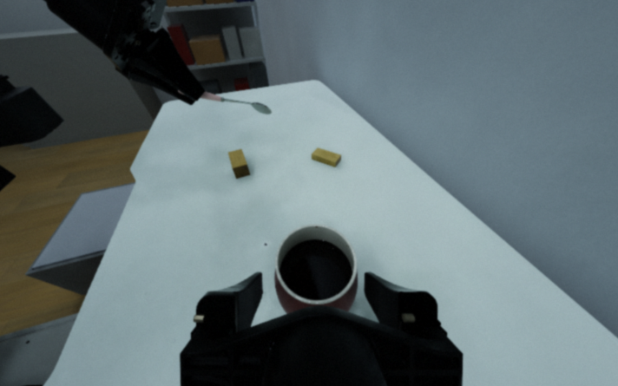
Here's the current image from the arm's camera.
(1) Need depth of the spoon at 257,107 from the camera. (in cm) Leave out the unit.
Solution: 34.4
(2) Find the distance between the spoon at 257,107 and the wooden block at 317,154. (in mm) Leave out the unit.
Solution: 149
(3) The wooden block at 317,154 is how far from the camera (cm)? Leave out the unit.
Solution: 41.4
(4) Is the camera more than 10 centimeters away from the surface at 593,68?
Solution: Yes
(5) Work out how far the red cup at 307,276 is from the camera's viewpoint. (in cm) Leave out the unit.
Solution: 20.8
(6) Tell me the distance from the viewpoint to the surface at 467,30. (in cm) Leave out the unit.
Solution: 27.1
